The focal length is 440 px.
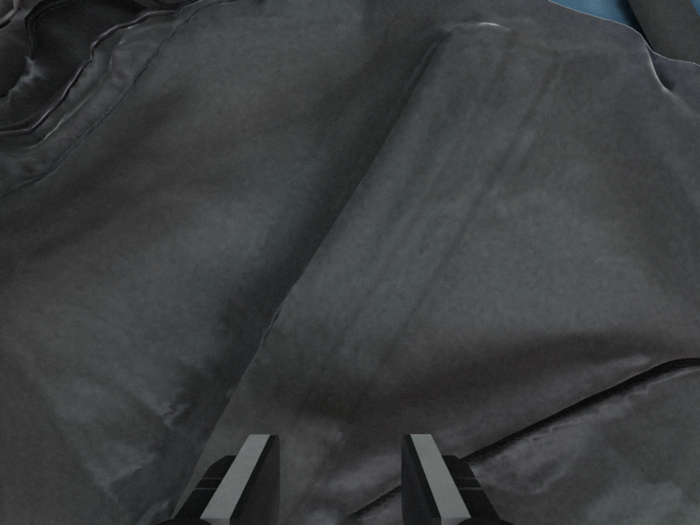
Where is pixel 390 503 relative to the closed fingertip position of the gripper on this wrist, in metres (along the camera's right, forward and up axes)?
(0.017, 0.061, -0.037)

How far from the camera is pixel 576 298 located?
5.70 inches

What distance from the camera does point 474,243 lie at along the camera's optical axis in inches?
5.71

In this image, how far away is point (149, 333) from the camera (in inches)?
6.16

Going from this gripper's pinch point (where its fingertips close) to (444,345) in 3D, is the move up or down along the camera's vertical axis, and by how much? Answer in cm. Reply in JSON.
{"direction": "up", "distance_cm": 2.5}

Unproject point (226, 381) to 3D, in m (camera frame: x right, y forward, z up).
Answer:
(-0.042, 0.152, -0.041)

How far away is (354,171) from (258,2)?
0.08 meters

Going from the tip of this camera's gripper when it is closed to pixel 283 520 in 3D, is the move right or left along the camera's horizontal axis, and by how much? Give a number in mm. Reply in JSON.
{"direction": "left", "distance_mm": 20}

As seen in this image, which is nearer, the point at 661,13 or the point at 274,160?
the point at 274,160

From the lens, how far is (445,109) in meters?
0.14

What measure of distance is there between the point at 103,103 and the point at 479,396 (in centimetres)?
17.2

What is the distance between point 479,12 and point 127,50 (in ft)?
0.41

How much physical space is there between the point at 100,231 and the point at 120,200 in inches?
0.48

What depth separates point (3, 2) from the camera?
15.5 cm

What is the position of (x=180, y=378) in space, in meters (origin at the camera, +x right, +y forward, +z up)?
(-0.061, 0.160, -0.042)

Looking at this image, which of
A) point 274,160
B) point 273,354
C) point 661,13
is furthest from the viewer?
point 661,13

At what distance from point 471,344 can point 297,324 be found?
58mm

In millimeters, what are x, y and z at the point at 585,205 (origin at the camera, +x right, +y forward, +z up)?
(76, 143, 18)

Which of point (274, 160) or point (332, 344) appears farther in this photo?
point (274, 160)

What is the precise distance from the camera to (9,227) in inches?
5.62

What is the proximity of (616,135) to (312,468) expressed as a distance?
0.15 meters

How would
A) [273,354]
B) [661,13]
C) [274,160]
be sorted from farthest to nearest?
[661,13] → [274,160] → [273,354]

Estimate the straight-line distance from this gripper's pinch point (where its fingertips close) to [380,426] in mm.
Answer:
50

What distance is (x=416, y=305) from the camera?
0.476 ft

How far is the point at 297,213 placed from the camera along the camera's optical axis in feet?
0.53

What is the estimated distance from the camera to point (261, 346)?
14.7 cm

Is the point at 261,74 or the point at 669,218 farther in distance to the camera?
the point at 261,74
